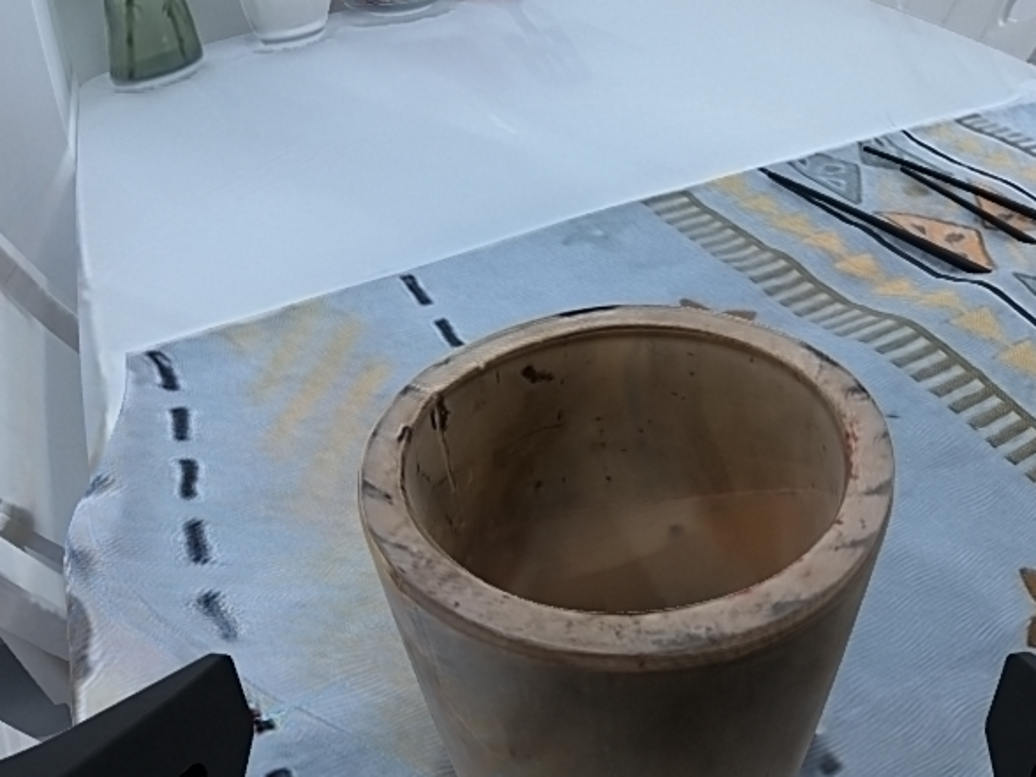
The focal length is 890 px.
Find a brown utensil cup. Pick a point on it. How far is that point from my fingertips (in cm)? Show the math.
Where the fingertips would meet: at (618, 709), depth ~ 10.4 cm
Brown utensil cup: at (705, 510), depth ~ 21.4 cm
Forward = object depth - fingertip depth = 21.4 - 10.4 = 11.0 cm
Right of the fingertips ~ 2.4 cm
Down from the fingertips ~ -0.8 cm
Straight-line distance = sqrt(forward**2 + right**2 + down**2) = sqrt(11.0**2 + 2.4**2 + (-0.8)**2) = 11.3 cm
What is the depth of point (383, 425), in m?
0.17
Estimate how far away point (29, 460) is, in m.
0.42
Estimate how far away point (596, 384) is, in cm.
19.5
